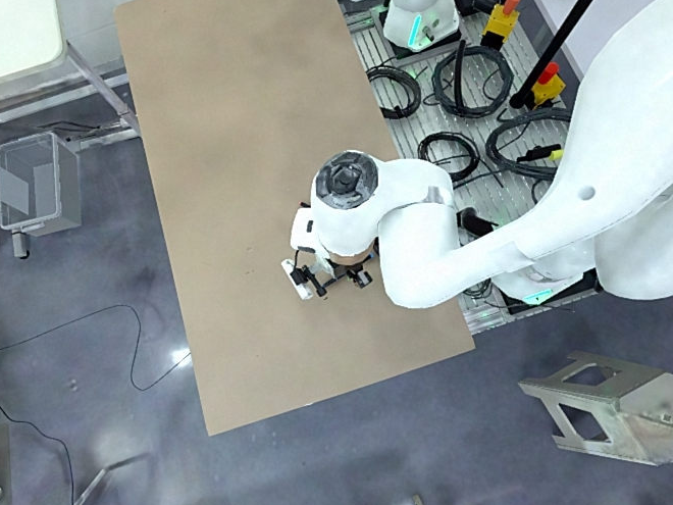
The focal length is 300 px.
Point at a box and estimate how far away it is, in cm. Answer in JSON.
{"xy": [60, 166], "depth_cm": 167.3}
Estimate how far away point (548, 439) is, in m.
1.42
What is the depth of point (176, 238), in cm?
72.5
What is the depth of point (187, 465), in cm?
148.3
